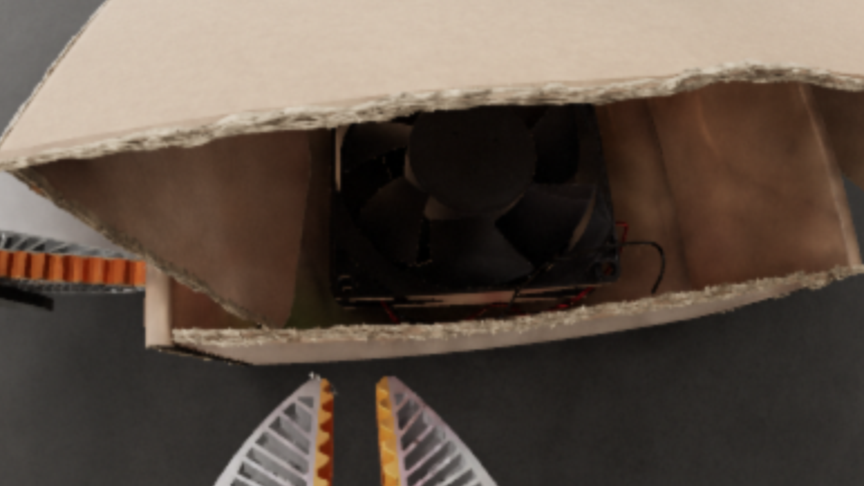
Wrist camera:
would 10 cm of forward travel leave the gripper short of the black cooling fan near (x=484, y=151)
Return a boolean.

false

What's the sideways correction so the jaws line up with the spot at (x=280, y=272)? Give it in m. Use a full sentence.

Relative to the jaws, the side-to-side position of the spot at (x=280, y=272) is 0.018 m left.

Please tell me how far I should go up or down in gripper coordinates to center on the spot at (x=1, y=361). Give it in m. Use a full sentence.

The TCP, moving up or down in the tool frame to center on the spot at (x=1, y=361), needs to go 0.046 m down.

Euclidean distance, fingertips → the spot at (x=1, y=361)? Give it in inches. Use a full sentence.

From the fingertips, the distance to the spot at (x=1, y=361) comes to 6.5 in.

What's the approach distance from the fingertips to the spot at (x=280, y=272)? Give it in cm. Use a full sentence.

The forward offset of the spot at (x=280, y=272) from the gripper's fingertips along the gripper's axis is 3.5 cm.

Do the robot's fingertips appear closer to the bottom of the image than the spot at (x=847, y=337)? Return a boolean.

True.

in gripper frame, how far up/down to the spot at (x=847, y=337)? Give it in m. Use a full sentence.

For the arm to point straight at the spot at (x=847, y=337), its up/down shift in gripper coordinates is 0.042 m down.

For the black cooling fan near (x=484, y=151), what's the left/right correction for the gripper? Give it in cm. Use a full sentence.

The side offset from the fingertips to the black cooling fan near (x=484, y=151) works out to 4.2 cm right.

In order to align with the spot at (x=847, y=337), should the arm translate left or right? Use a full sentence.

From the hand's current position, the spot at (x=847, y=337) is to the right.

